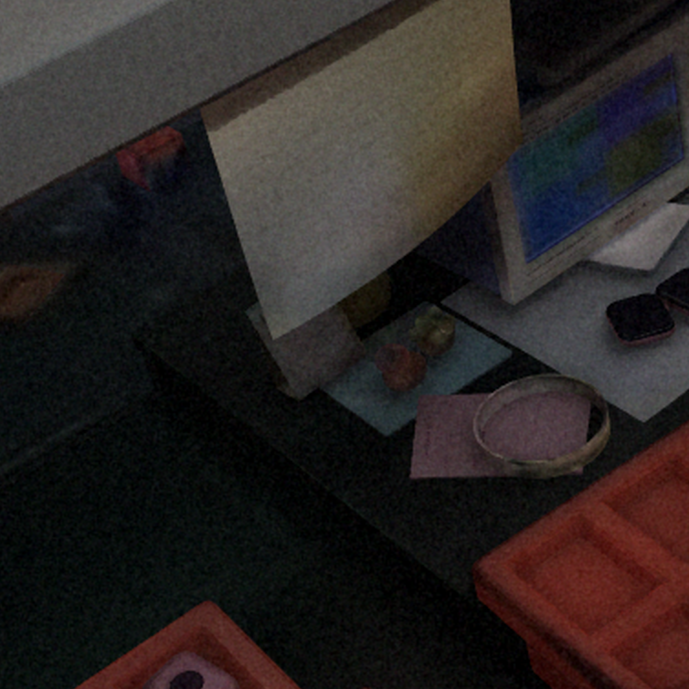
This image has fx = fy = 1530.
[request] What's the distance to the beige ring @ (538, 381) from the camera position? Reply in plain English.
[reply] The beige ring @ (538, 381) appears at a camera distance of 38.9 inches.
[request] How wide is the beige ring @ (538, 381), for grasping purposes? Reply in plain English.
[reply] Width-wise, the beige ring @ (538, 381) comes in at 3.3 inches.
